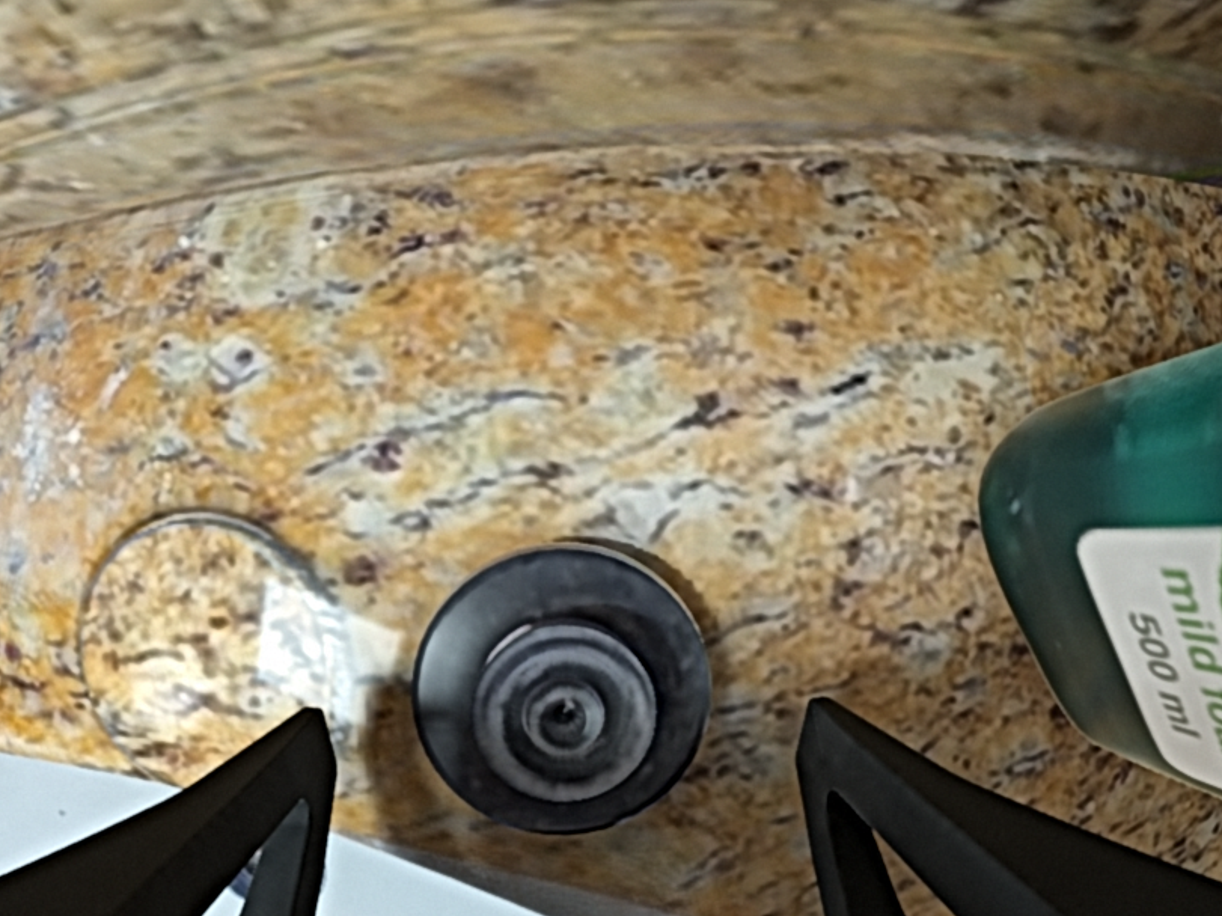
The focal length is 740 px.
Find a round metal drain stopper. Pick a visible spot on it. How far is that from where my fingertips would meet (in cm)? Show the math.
Where the fingertips would meet: at (567, 742), depth ≈ 10.5 cm
Round metal drain stopper: at (541, 725), depth ≈ 10.0 cm
Ahead = object depth - fingertip depth = 10.0 - 10.5 = -0.5 cm
Right of the fingertips ≈ -0.4 cm
Down from the fingertips ≈ -0.5 cm
Total distance = √(ahead² + right² + down²) = √((-0.5)² + (-0.4)² + (-0.5)²) = 0.8 cm
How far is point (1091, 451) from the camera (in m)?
0.085
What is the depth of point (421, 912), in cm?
25.8
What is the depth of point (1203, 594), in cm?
6.5
